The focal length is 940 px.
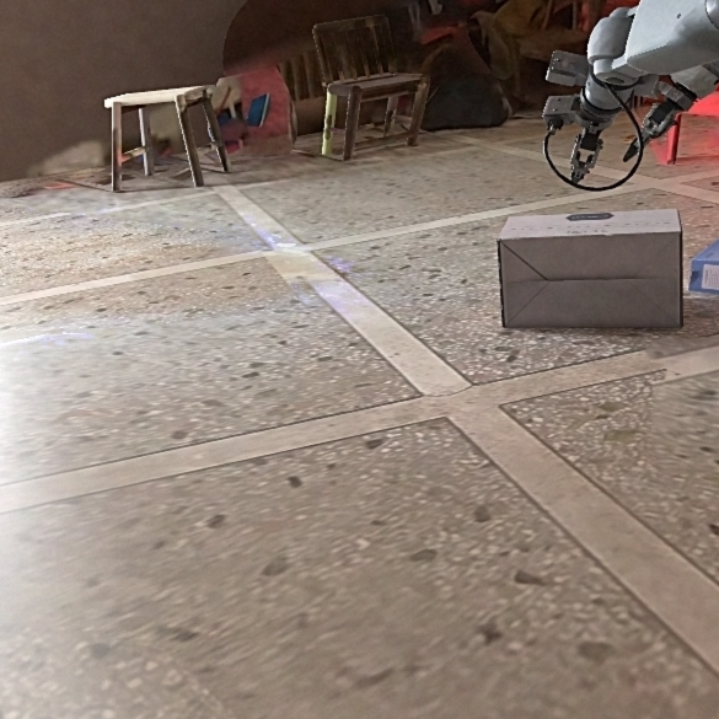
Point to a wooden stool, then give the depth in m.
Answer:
[197,97], 3.329 m

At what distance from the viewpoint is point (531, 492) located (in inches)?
44.17

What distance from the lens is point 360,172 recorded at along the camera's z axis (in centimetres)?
323.9

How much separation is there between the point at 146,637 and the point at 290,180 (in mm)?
2512

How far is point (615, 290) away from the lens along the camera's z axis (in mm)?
1562

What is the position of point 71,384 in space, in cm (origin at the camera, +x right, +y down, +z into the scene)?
(-50.0, 4.0, 158.7)

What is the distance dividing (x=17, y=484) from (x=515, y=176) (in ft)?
6.57

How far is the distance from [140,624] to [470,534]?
0.36 meters

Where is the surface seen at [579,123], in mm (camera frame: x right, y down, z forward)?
(334, -367, 1460)

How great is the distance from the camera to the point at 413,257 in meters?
2.12

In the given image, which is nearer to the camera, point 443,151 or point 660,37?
point 660,37

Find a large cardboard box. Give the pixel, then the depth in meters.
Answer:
(628, 264), 1.544 meters

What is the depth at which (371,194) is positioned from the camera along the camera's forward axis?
285.0 cm

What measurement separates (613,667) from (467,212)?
177.2 cm

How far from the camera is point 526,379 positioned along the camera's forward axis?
1.43 metres

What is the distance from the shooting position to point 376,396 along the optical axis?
1417 mm

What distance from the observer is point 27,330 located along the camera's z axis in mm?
1910

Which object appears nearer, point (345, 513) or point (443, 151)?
point (345, 513)

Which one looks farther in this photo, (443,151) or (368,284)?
(443,151)
